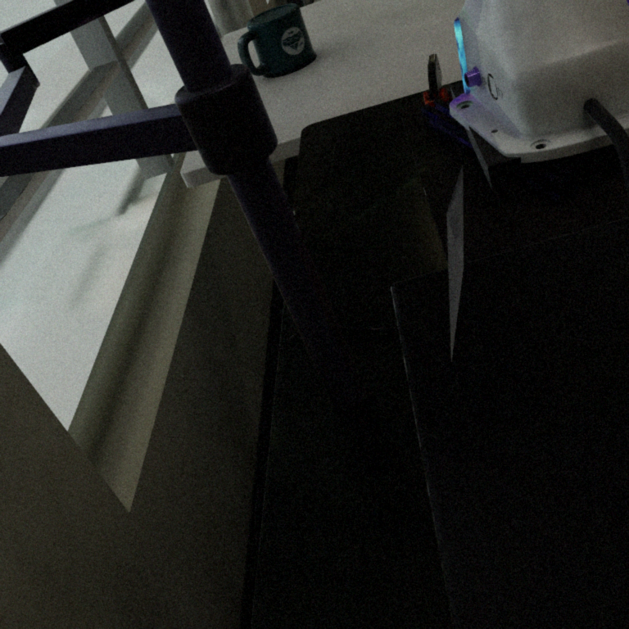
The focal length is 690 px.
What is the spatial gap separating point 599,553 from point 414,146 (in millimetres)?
571

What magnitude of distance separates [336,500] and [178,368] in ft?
2.711

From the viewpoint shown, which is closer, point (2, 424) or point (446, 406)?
point (446, 406)

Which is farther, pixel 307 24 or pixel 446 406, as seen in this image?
pixel 307 24

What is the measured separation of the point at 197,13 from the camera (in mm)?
323

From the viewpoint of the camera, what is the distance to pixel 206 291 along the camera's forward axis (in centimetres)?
144.3

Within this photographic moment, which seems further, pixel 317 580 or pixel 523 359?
pixel 317 580

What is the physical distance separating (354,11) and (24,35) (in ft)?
2.950

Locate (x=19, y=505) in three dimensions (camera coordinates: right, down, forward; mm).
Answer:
(-306, 198, 711)

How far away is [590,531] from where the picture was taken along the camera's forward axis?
265mm

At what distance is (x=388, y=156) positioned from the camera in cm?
76.8

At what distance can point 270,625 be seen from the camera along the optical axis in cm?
36.2

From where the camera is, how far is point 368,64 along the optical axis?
1.117m

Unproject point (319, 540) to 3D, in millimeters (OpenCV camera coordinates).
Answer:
(3, 130, 394)

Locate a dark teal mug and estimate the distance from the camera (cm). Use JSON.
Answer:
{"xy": [282, 33], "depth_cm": 117.7}

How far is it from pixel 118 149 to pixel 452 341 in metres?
0.221

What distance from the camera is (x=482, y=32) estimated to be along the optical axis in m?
0.600

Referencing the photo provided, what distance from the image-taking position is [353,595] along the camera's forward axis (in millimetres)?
360
